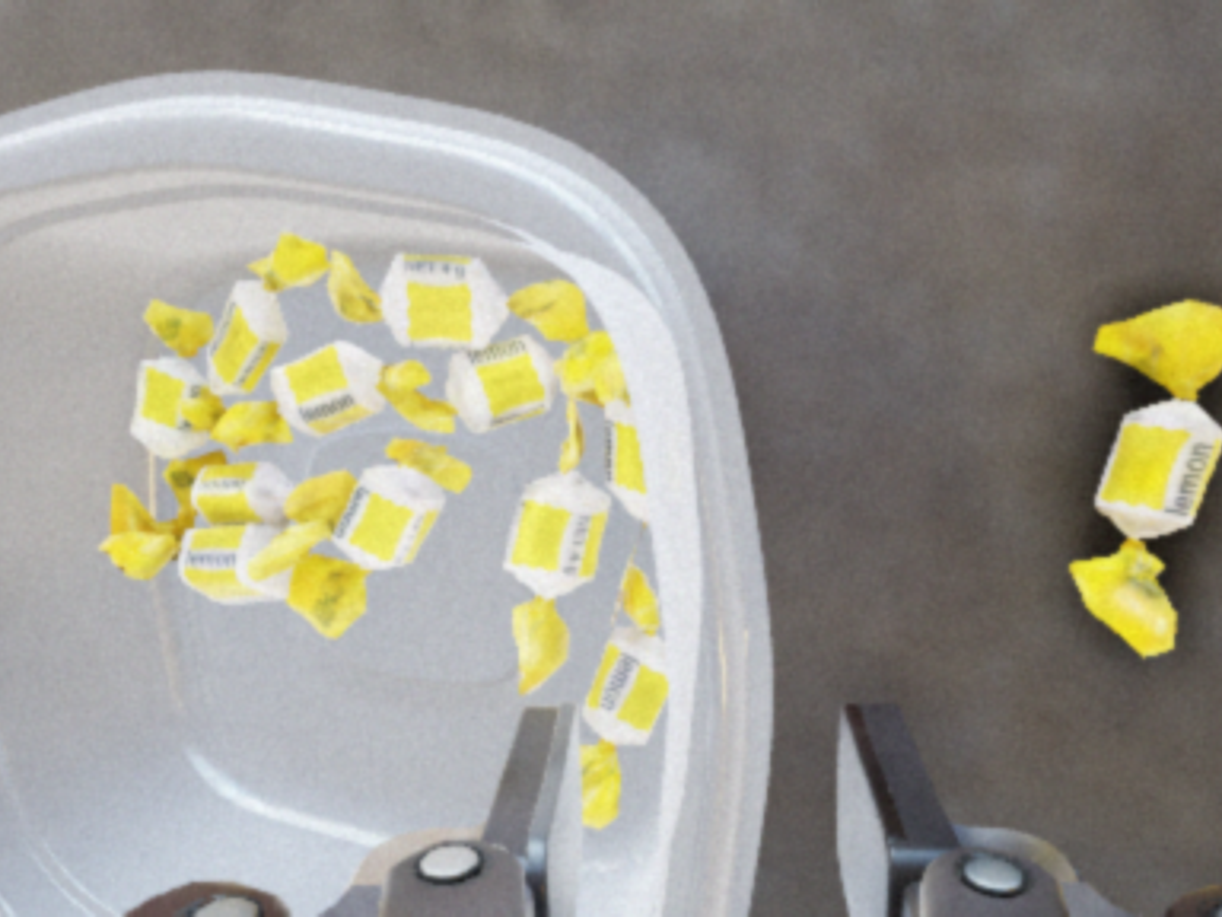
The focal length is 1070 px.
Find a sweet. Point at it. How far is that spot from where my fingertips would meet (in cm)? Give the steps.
Where the fingertips would meet: at (710, 770), depth ≈ 13.9 cm
Sweet: at (408, 304), depth ≈ 20.6 cm
Ahead = object depth - fingertip depth = 20.6 - 13.9 = 6.7 cm
Right of the fingertips ≈ -5.6 cm
Down from the fingertips ≈ -7.0 cm
Distance = √(ahead² + right² + down²) = √(6.7² + (-5.6)² + (-7.0)²) = 11.2 cm
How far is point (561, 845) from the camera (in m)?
0.11
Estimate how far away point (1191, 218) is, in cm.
17.3
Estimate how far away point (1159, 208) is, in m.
0.17
